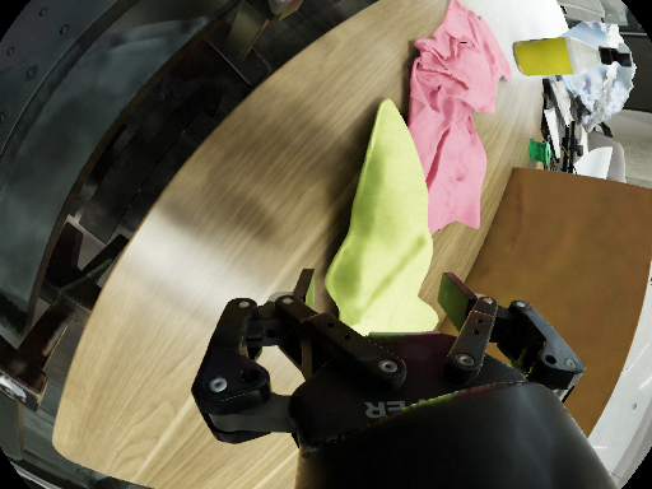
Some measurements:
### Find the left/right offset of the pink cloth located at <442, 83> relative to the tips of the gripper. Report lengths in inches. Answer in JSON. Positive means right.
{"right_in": 3.3}

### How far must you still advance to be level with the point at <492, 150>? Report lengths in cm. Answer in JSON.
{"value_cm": 20.2}

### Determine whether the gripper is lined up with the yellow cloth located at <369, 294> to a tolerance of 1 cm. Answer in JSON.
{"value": false}

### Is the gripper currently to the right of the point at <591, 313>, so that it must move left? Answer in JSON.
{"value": false}

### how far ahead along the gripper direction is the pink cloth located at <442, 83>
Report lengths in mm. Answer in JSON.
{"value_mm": 104}

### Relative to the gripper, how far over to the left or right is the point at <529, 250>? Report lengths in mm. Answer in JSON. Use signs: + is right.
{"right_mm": 247}

